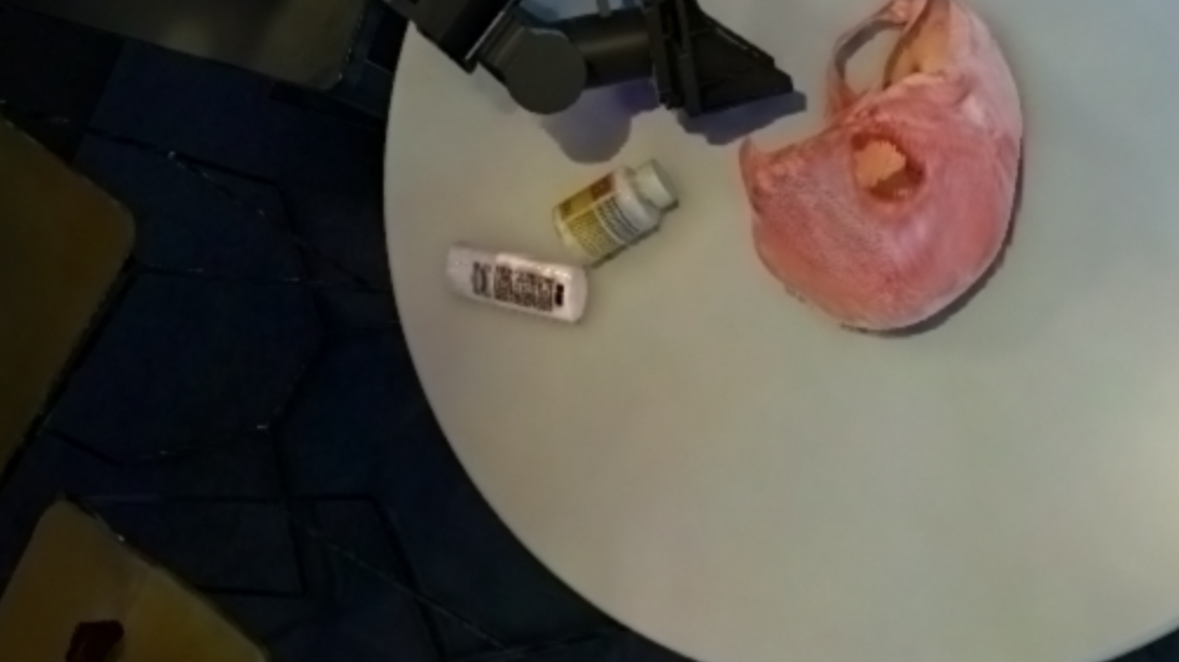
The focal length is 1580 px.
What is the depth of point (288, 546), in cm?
259.8
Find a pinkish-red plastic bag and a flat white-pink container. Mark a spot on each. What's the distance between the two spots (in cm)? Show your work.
Pinkish-red plastic bag: at (817, 183), depth ≈ 105.2 cm
Flat white-pink container: at (534, 288), depth ≈ 128.0 cm
Gap in the image plane ≈ 24.2 cm
Depth gap = 128.0 - 105.2 = 22.8 cm
Distance = √(gap in the image plane² + depth gap²) = √(24.2² + 22.8²) = 33.2 cm
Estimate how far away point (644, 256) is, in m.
1.290
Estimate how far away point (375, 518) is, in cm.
255.2
